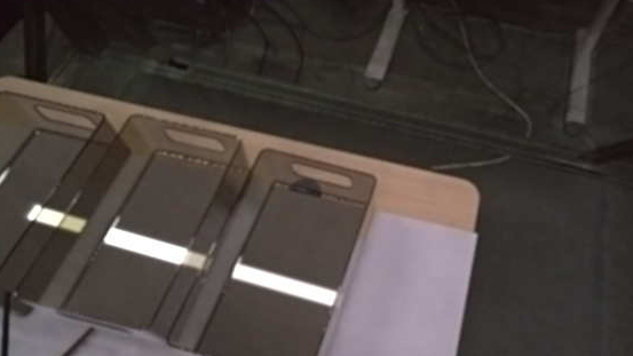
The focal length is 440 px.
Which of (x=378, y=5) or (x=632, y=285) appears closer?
(x=632, y=285)

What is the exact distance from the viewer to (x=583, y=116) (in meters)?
1.384

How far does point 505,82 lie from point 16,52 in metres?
1.742

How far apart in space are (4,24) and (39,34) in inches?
15.81

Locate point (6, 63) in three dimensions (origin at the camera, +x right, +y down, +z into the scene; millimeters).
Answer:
(-1047, -378, 1819)

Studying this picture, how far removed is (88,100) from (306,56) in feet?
3.331

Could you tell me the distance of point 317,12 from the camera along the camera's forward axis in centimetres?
182.7

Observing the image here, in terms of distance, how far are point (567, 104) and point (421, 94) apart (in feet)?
1.626

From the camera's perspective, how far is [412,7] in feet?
5.851

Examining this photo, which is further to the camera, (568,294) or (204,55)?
(204,55)

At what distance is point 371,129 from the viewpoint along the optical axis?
1.485 meters

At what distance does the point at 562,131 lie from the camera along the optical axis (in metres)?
1.395

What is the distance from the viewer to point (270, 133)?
152.2cm

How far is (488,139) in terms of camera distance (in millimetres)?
1387

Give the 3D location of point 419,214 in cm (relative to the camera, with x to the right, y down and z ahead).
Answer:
(15.2, 5.4, 61.7)

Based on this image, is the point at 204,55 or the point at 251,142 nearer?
the point at 251,142

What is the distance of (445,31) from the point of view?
1.704 m
